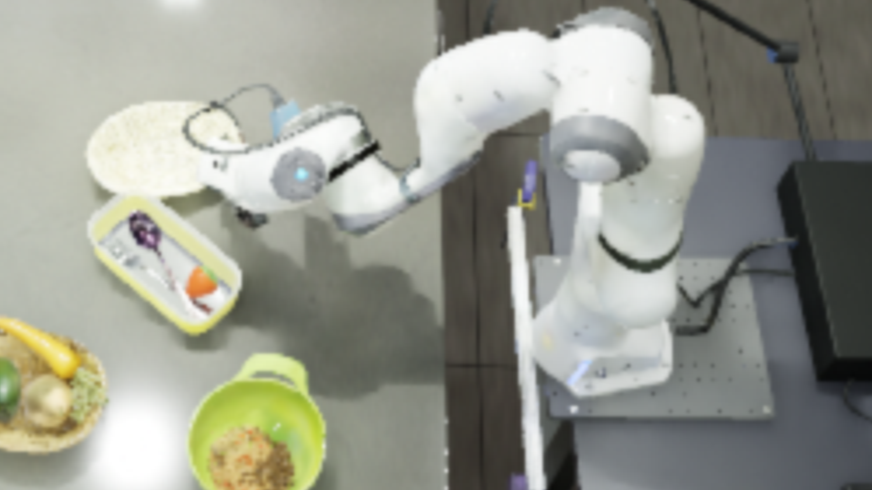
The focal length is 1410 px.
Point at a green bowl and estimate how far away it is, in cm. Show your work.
Location: (278, 411)
Opposite edges: (189, 464), (318, 412)
Span in pixels = √((318 − 189)² + (464 − 412)²) = 139 px
Actual span ≈ 18.7 cm
Distance = focal length × actual span / span in pixels = 1410 × 18.7 / 139 = 189.7 cm
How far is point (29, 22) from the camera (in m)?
2.320
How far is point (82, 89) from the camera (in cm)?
226.4
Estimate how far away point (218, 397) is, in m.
1.947
